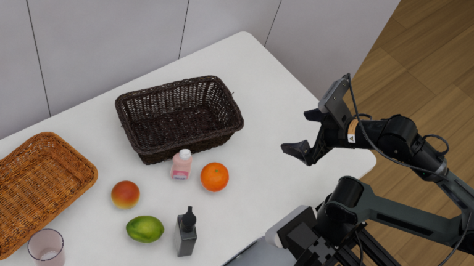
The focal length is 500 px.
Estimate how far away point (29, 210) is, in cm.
112.1
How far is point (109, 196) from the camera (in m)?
1.197
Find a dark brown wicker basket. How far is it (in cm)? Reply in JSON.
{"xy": [223, 135], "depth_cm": 124.2}
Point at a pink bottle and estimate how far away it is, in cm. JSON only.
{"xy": [182, 167], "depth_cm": 120.3}
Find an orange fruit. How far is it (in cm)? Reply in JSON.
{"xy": [217, 174], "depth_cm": 121.5}
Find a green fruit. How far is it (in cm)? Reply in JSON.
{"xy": [139, 225], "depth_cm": 110.0}
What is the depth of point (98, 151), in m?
1.262
